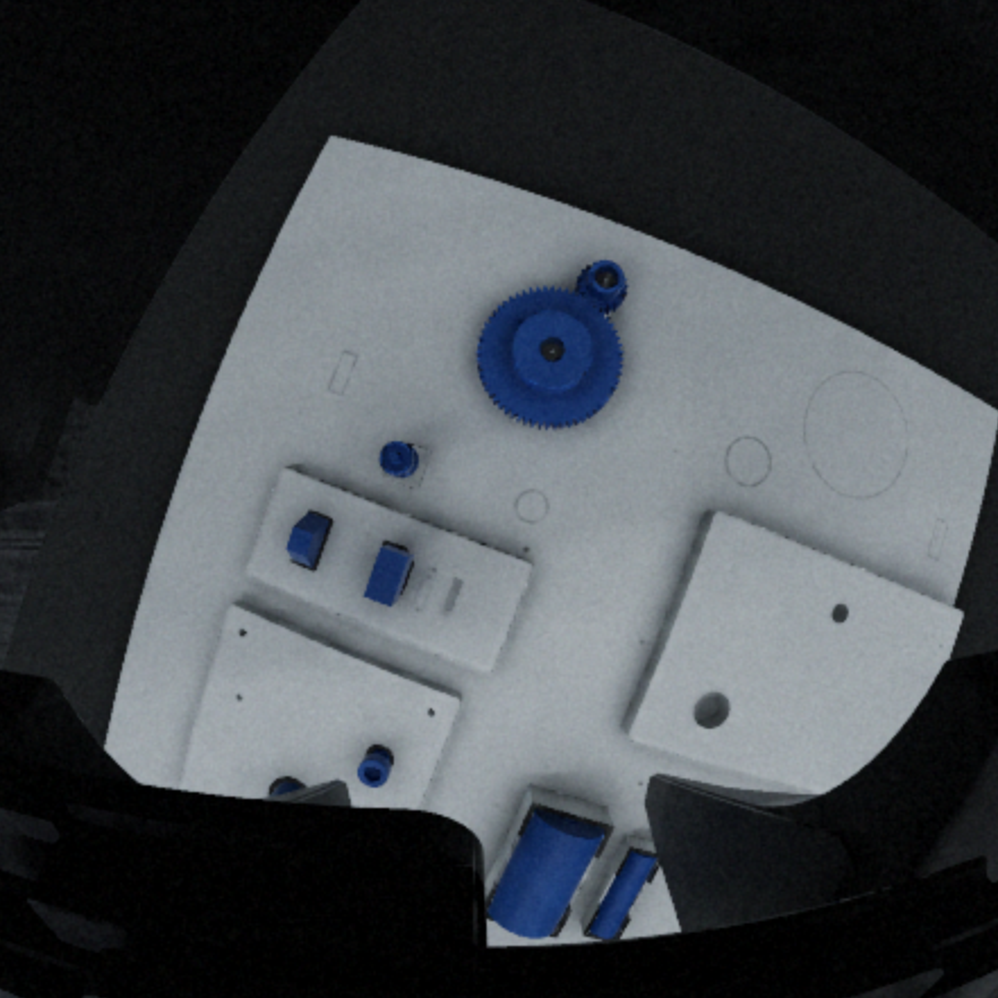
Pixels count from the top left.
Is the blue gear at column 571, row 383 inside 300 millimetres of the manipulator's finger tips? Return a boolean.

true

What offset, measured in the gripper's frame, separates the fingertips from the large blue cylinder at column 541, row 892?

right 20 millimetres, down 123 millimetres and forward 44 millimetres

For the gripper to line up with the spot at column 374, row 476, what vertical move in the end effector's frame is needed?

up 23 millimetres

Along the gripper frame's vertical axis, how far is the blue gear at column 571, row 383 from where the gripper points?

up 65 millimetres

